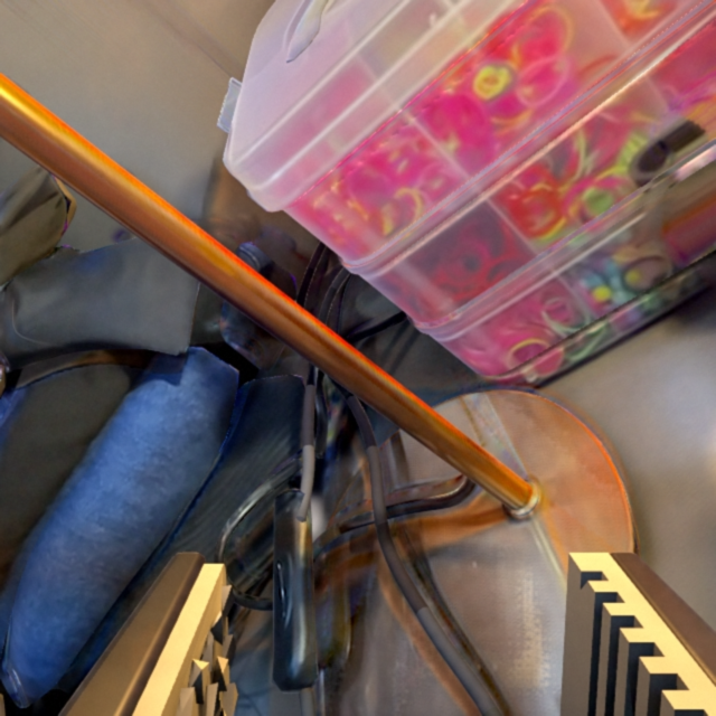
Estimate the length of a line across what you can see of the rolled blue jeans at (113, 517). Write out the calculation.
Real span: about 17.3 cm
Edge pixels: (6, 689), (215, 356)
Span in the image = sqrt((215 - 6)^2 + (689 - 356)^2) = 393 px
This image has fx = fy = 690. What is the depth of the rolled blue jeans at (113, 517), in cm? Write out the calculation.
Depth = focal length * real span / span in the image = 690 * 17.3 / 393 = 30.4 cm
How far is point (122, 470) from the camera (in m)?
0.295
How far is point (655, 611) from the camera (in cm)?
6.0
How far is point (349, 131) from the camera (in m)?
0.204
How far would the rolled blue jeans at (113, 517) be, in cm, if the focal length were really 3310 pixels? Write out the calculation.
Depth = focal length * real span / span in the image = 3310 * 17.3 / 393 = 145.7 cm
